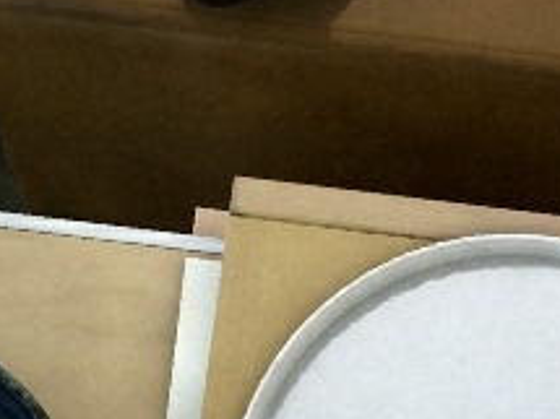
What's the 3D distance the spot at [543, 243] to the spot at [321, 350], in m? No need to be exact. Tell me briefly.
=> About 0.1 meters.
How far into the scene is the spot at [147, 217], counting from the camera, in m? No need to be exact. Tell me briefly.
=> Depth: 1.9 meters.
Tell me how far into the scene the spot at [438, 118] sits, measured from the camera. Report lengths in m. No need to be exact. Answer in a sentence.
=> That's 1.6 meters.
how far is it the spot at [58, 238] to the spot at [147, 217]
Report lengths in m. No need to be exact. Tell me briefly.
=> About 0.5 meters apart.
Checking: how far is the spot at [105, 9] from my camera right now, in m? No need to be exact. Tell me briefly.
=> Looks like 1.5 meters.
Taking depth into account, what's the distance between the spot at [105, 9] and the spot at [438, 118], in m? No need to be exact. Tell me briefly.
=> approx 0.2 meters
